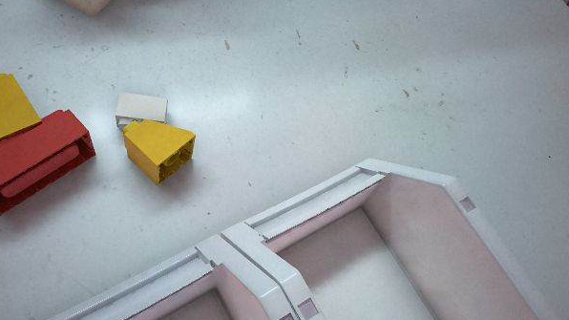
Q: which is deeper pixel (533, 30) or the yellow toy brick at (157, 160)
Tell me briefly.
A: I'd go with pixel (533, 30).
Q: Is the red toy brick at (16, 167) more distant from the camera than 380 millimetres?
A: nope
Q: How much is the distance from the red toy brick at (16, 167) to the yellow toy brick at (157, 160)? Tell me briefly.
A: The distance is about 73 millimetres.
Q: Pixel (366, 36) is further than pixel (258, 92) by how much? Tell me briefly.
A: Roughly 65 millimetres farther from the camera.
Q: Checking: how far is pixel (275, 139) from my camera right now? Tell me briefly.
A: 293 millimetres or so.
Q: What's the z-distance of pixel (262, 131) from the camera? Tell me briefly.
A: Looks like 293 millimetres.
